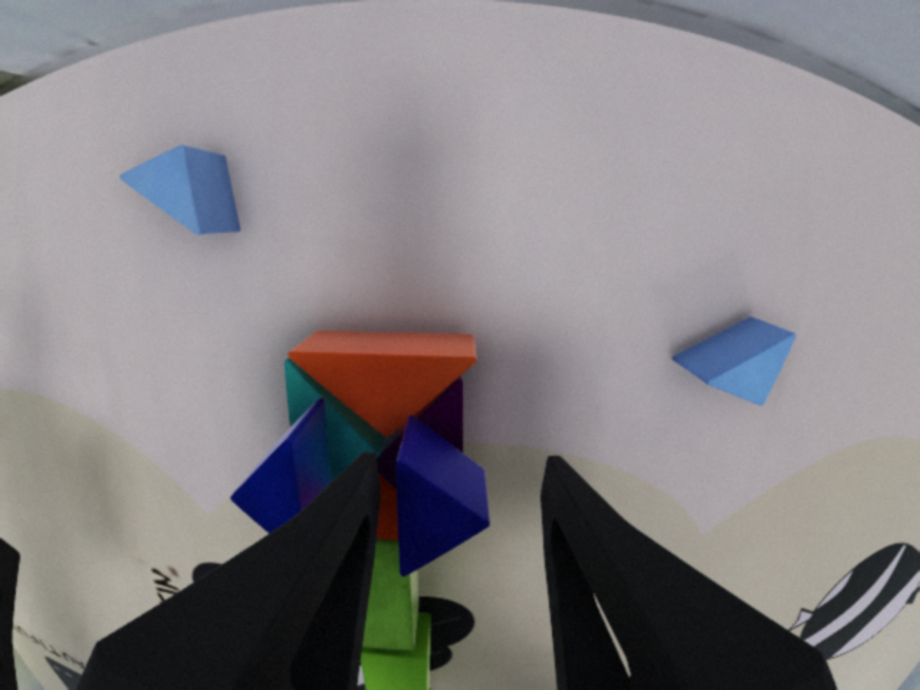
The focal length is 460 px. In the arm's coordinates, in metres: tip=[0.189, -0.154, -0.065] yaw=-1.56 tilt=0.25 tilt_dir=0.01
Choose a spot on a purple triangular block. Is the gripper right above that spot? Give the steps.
Purple triangular block: pixel (449, 421)
Going straight down, the gripper lands at: (461, 431)
Gap right in the picture ≈ -0.003 m
Gap up in the picture ≈ 0.002 m
Picture right, in the arm's axes = (cos(yaw), sin(yaw)) = (cos(-1.56), sin(-1.56)) = (0.011, -1.000)
Picture up, in the arm's axes = (-sin(yaw), cos(yaw)) = (1.000, 0.011)
Move = gap right · picture right + gap up · picture up = -0.003 · (0.011, -1.000) + 0.002 · (1.000, 0.011) = (0.002, 0.003) m
Goal = tip + move = (0.189, -0.154) + (0.002, 0.003) = (0.191, -0.151) m
Length of the move = √(0.002² + 0.003²) = 0.004 m
Lined up (within 0.02 m)? 0.004 < 0.02, so yes
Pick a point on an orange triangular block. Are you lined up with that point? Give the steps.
Orange triangular block: pixel (342, 364)
Going straight down, the gripper lands at: (461, 431)
Gap right in the picture ≈ -0.033 m
Gap up in the picture ≈ 0.018 m
Picture right, in the arm's axes = (cos(yaw), sin(yaw)) = (cos(-1.56), sin(-1.56)) = (0.011, -1.000)
Picture up, in the arm's axes = (-sin(yaw), cos(yaw)) = (1.000, 0.011)
Move = gap right · picture right + gap up · picture up = -0.033 · (0.011, -1.000) + 0.018 · (1.000, 0.011) = (0.018, 0.033) m
Goal = tip + move = (0.189, -0.154) + (0.018, 0.033) = (0.207, -0.121) m
Length of the move = √(0.018² + 0.033²) = 0.038 m
Lined up (within 0.02 m)? 0.038 ≥ 0.02, so no
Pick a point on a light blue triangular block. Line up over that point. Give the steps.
Light blue triangular block: pixel (197, 194)
Going straight down, the gripper lands at: (461, 431)
Gap right in the picture ≈ -0.079 m
Gap up in the picture ≈ 0.068 m
Picture right, in the arm's axes = (cos(yaw), sin(yaw)) = (cos(-1.56), sin(-1.56)) = (0.011, -1.000)
Picture up, in the arm's axes = (-sin(yaw), cos(yaw)) = (1.000, 0.011)
Move = gap right · picture right + gap up · picture up = -0.079 · (0.011, -1.000) + 0.068 · (1.000, 0.011) = (0.067, 0.080) m
Goal = tip + move = (0.189, -0.154) + (0.067, 0.080) = (0.256, -0.074) m
Length of the move = √(0.067² + 0.080²) = 0.104 m
Lined up already (within 0.02 m)? 0.104 ≥ 0.02, so no
